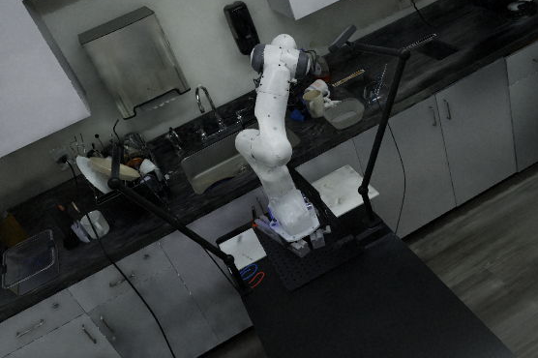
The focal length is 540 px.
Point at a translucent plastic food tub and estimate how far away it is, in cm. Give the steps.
Location: (347, 113)
Edge pixels: (328, 121), (362, 104)
Size in pixels = sqrt((362 - 328)^2 + (121 - 104)^2) = 38 px
Real size ≈ 17.8 cm
Distance from the camera = focal length * real size / size in pixels = 540 * 17.8 / 38 = 252.9 cm
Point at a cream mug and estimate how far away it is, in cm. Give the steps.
Location: (311, 97)
Edge pixels: (310, 91), (319, 117)
Size in pixels = sqrt((319 - 310)^2 + (117 - 91)^2) = 28 px
Real size ≈ 13.4 cm
Distance from the camera = focal length * real size / size in pixels = 540 * 13.4 / 28 = 258.4 cm
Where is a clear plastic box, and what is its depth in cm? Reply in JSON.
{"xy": [34, 263], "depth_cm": 215.7}
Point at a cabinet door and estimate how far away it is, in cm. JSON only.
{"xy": [489, 158], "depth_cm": 286.8}
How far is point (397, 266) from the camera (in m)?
1.843
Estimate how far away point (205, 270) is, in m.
2.425
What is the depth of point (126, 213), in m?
2.289
